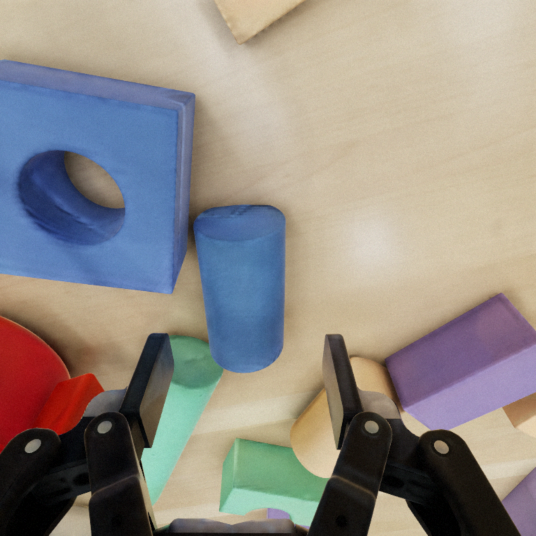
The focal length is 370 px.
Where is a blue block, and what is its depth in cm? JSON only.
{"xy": [241, 278], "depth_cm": 15.4}
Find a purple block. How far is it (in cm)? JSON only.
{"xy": [455, 387], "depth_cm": 19.1}
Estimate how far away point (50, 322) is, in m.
0.215
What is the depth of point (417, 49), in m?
0.140
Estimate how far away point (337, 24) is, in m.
0.136
